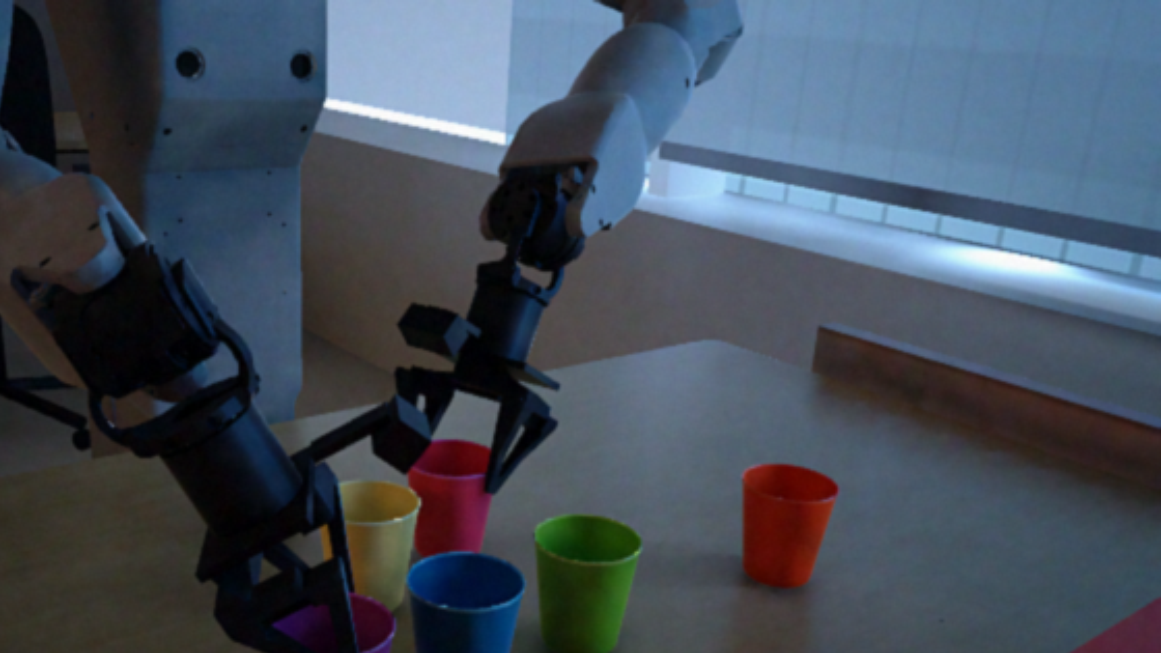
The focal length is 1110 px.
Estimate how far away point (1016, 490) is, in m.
1.108
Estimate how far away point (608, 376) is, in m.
1.381
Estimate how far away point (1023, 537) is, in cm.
100.4
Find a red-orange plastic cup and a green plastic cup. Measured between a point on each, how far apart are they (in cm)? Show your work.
Red-orange plastic cup: at (776, 492), depth ~ 92.4 cm
Green plastic cup: at (581, 612), depth ~ 75.5 cm
Difference across the image ~ 18.8 cm
Depth difference = 92.4 - 75.5 = 16.9 cm
Distance = sqrt(difference across the image**2 + depth difference**2) = sqrt(18.8**2 + 16.9**2) = 25.3 cm
